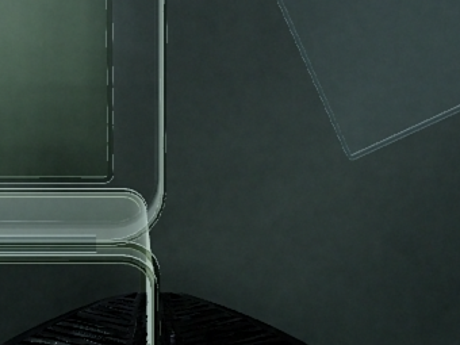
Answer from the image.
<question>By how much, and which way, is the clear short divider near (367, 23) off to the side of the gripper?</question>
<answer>In the left-right direction, the clear short divider near (367, 23) is displaced from the claw by 52 mm right.</answer>
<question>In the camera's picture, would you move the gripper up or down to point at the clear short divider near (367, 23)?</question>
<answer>Per the wrist feed, pointing the jaws at the clear short divider near (367, 23) needs a move up.</answer>
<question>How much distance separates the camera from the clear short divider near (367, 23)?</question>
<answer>Along the camera's viewing axis, the clear short divider near (367, 23) is 215 mm out.</answer>
